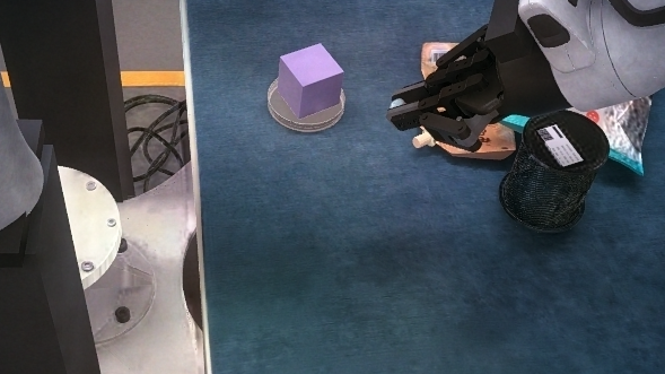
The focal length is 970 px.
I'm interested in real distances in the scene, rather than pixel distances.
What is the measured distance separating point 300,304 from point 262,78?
0.994ft

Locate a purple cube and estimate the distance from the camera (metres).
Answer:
(313,80), 1.002 metres

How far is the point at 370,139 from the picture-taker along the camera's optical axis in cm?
103.8

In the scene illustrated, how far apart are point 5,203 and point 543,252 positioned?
20.42 inches

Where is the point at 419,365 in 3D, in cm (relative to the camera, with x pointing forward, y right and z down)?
(86.4, 7.8, 16.0)

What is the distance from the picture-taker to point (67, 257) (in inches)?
42.74

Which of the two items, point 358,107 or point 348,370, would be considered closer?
point 348,370

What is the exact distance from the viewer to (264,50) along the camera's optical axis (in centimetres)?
111.6

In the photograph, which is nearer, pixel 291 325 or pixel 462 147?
pixel 462 147

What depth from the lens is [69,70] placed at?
4.604 ft

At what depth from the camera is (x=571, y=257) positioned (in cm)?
95.7

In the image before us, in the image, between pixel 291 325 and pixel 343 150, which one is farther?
pixel 343 150

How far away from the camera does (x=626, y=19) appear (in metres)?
0.678

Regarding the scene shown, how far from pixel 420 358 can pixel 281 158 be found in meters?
0.267

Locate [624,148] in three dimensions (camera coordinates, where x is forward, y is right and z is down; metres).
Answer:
(1.022, 0.309, -0.040)

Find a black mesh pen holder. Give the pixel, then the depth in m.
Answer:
[545,140], 0.931 m

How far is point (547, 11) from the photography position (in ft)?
2.266

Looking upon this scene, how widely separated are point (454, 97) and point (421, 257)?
198 mm

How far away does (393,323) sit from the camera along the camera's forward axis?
89.0 centimetres
